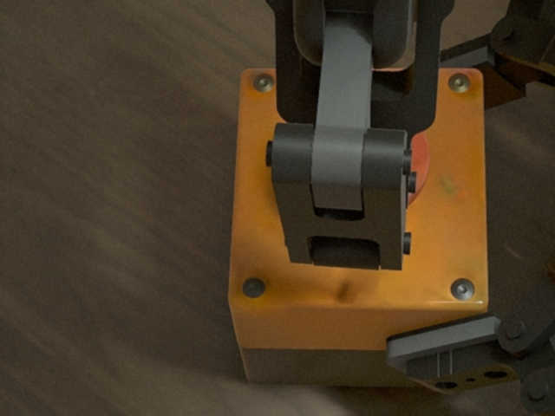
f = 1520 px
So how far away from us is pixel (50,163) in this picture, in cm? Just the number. 51.1
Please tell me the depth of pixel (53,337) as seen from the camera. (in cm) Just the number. 48.3
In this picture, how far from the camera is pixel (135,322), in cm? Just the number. 48.3
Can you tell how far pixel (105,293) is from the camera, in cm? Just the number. 48.8
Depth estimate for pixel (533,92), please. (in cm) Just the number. 51.1
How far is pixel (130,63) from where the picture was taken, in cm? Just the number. 52.6
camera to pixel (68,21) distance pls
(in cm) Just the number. 53.5
